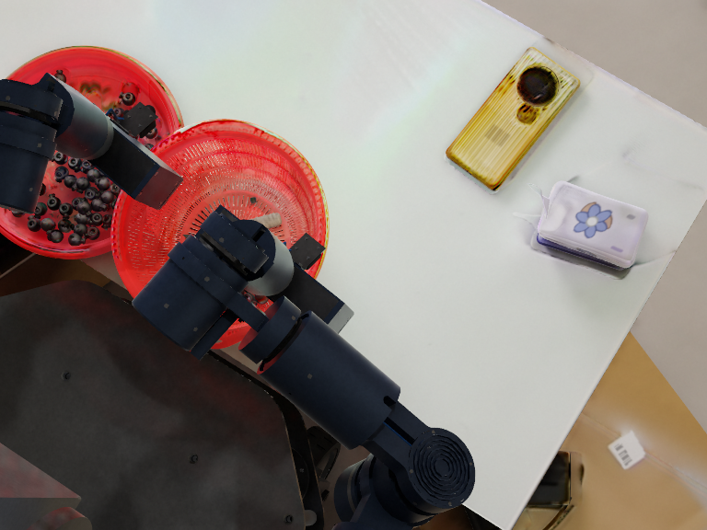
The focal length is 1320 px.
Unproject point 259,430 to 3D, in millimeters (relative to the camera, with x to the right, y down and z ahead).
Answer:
(-115, 201, 1618)

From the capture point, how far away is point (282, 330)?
3.701 ft

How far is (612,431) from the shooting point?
1.874 m

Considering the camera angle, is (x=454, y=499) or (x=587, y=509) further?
(x=587, y=509)

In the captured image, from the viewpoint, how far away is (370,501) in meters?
1.203

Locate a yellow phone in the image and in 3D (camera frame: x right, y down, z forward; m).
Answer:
(488,135), at (0.156, -0.149, 1.526)

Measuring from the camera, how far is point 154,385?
164.7 cm

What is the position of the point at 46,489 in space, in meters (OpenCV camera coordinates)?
(-0.256, 0.188, 1.110)

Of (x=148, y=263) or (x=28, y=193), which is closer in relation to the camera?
(x=28, y=193)

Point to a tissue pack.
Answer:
(565,208)

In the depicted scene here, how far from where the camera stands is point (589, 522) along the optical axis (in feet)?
6.094

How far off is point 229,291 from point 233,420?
1.752 feet

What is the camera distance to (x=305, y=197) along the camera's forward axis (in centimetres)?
150.3

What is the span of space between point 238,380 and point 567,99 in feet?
1.715

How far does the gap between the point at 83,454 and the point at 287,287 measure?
50.0 centimetres

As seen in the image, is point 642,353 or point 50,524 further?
point 642,353

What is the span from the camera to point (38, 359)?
167.5 centimetres

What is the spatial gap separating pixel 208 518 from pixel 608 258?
57.5cm

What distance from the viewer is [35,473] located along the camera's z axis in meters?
1.148
